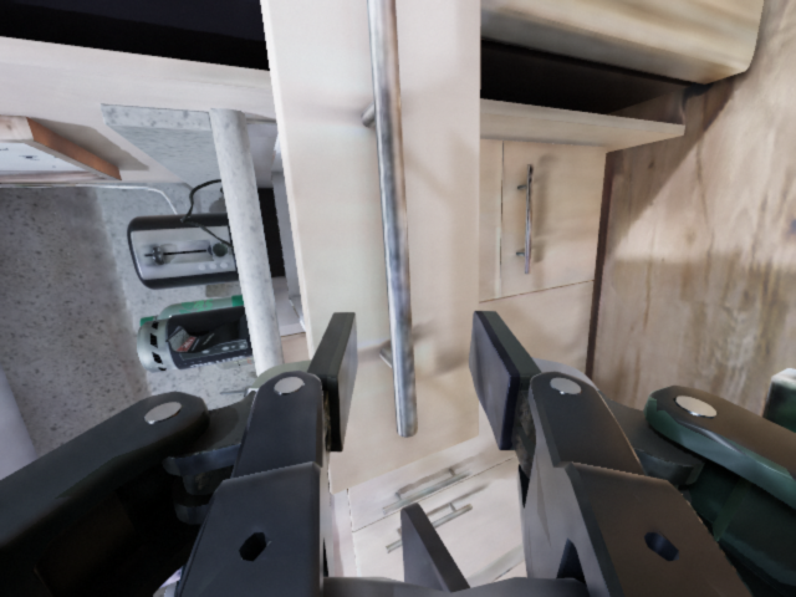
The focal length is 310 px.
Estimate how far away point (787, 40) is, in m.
0.498
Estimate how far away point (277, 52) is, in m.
0.135
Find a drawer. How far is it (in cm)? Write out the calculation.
Location: (552, 200)
Endpoints: (550, 288), (554, 144)
Size in the image = √((554 - 550)² + (288 - 144)²) = 144 px
True size ≈ 29.6 cm
Distance from the camera = focal length · true size / size in the image = 310 · 29.6 / 144 = 63.7 cm
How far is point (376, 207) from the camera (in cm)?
16.7
